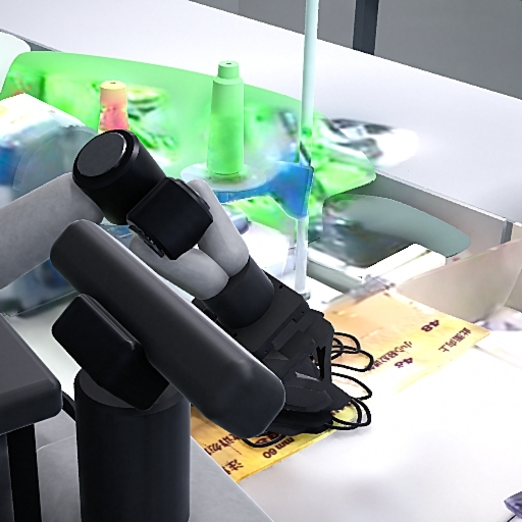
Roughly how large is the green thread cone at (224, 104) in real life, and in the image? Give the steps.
True span ~ 14.8 cm
Endpoints: (224, 61), (224, 180)
Apparent span = 180 - 61 = 119 px
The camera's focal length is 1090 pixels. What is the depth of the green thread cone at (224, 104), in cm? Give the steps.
Depth = focal length * true span / apparent span = 1090 * 14.8 / 119 = 135.6 cm
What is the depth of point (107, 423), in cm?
54.1
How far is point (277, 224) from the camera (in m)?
1.701
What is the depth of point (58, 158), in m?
1.380
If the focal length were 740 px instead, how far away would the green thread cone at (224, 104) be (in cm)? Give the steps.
Depth = focal length * true span / apparent span = 740 * 14.8 / 119 = 92.0 cm
